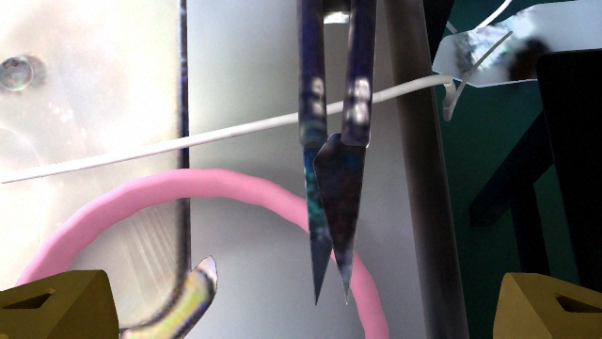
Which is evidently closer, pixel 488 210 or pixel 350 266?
pixel 350 266

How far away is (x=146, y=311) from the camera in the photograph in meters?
0.30

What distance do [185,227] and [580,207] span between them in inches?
16.95

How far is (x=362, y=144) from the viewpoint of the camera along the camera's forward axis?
14.9 centimetres

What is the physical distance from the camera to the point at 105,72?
0.33 m

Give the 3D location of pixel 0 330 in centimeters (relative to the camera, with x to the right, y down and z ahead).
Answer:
(-3.3, 1.8, 7.7)

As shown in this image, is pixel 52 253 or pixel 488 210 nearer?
pixel 52 253

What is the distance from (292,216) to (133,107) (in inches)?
3.83

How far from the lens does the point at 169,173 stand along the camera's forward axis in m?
0.29

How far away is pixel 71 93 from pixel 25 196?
0.175 ft

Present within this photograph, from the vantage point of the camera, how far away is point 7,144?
32.3 centimetres

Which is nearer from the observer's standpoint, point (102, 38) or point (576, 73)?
point (102, 38)

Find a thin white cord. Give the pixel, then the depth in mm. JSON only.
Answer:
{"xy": [75, 167], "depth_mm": 314}

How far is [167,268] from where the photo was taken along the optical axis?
0.992 ft

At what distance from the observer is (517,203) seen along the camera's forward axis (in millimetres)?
852

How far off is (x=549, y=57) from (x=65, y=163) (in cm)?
50.4

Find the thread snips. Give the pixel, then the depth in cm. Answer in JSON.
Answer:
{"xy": [332, 174], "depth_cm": 14.9}

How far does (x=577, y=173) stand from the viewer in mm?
626

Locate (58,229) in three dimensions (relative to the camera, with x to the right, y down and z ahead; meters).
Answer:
(-0.100, 0.025, 0.284)
